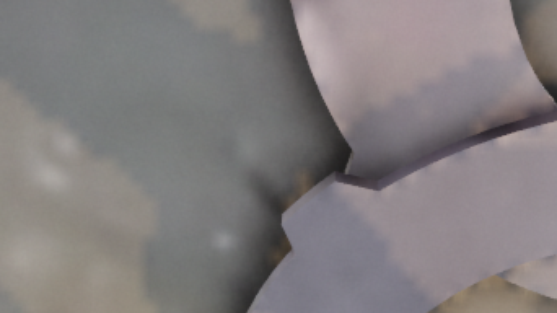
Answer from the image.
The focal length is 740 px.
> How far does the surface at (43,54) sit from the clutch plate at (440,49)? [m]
0.040 m
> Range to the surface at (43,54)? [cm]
7.7 cm
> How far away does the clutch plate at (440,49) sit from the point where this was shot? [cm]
7.2 cm
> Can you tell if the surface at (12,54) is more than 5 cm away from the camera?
Yes
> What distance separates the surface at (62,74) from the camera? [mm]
78 mm
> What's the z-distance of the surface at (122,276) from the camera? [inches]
3.7 in
